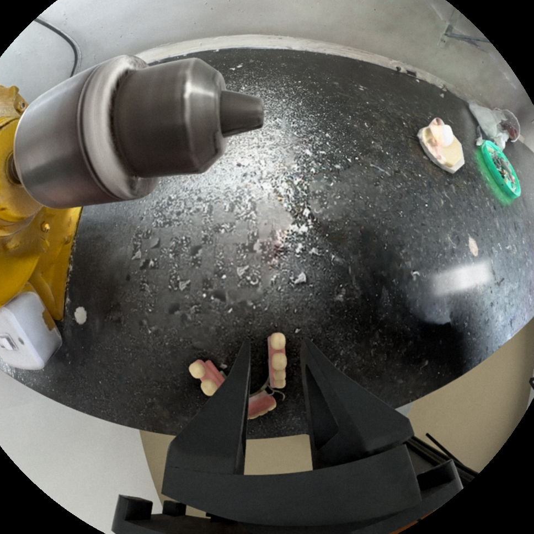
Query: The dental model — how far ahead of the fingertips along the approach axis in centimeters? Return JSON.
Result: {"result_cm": 12.1}
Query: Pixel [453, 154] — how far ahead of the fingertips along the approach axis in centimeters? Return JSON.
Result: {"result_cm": 11.5}
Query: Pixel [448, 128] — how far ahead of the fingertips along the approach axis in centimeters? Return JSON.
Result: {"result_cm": 12.1}
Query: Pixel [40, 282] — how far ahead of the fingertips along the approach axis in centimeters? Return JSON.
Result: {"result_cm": 1.6}
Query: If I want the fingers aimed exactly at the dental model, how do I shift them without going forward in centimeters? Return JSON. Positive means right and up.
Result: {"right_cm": 22.6, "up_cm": 13.8}
